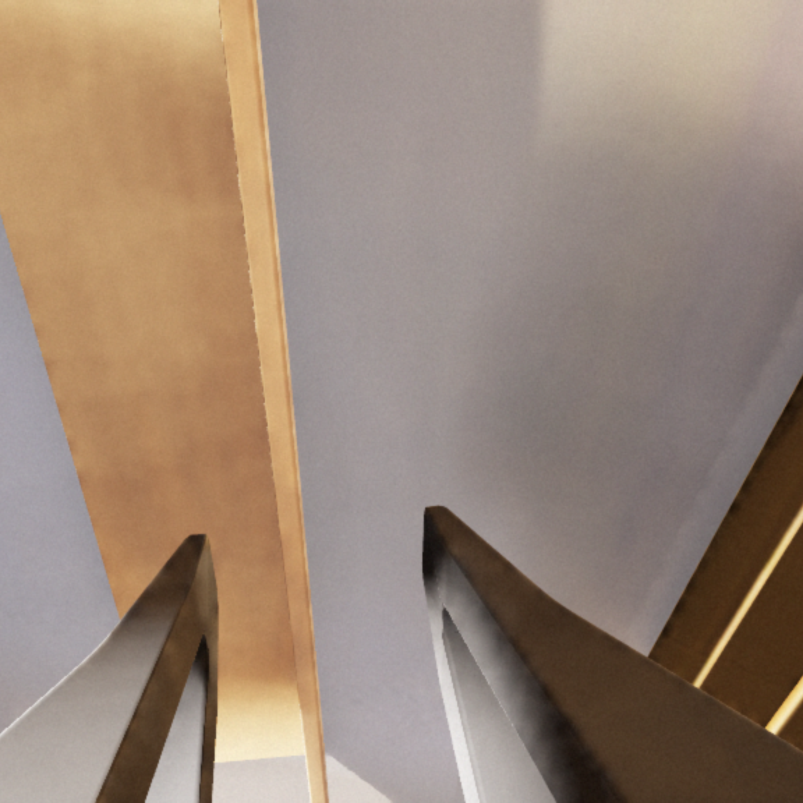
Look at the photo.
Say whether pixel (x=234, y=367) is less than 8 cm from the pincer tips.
Yes
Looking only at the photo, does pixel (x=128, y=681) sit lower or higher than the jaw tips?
Lower
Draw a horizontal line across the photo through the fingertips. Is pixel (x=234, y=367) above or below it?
Above
